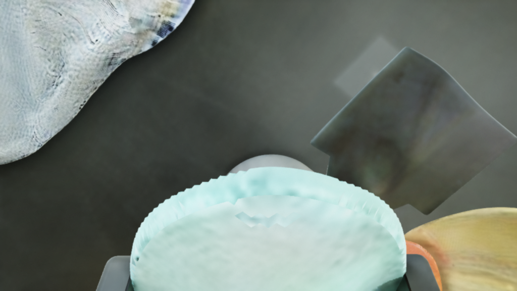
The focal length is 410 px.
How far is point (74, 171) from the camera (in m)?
0.421
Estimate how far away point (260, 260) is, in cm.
6.7
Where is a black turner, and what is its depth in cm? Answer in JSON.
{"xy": [430, 126], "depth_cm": 21.9}
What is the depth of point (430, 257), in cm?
24.3
